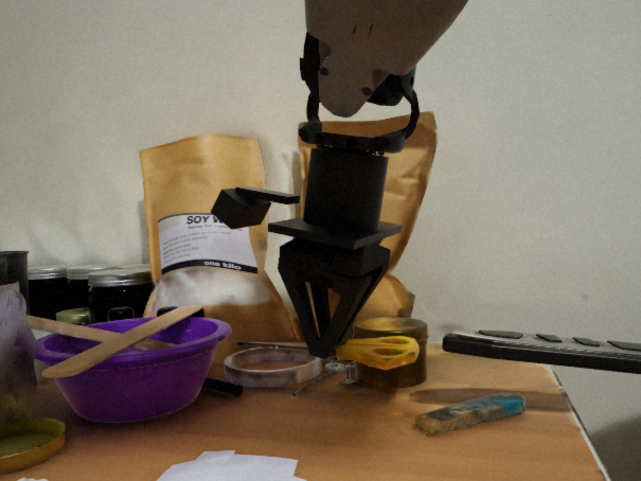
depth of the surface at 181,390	40.2 centimeters
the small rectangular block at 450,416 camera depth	35.2 centimeters
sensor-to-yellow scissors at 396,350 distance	38.2 centimeters
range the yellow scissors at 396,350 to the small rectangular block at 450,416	5.9 centimeters
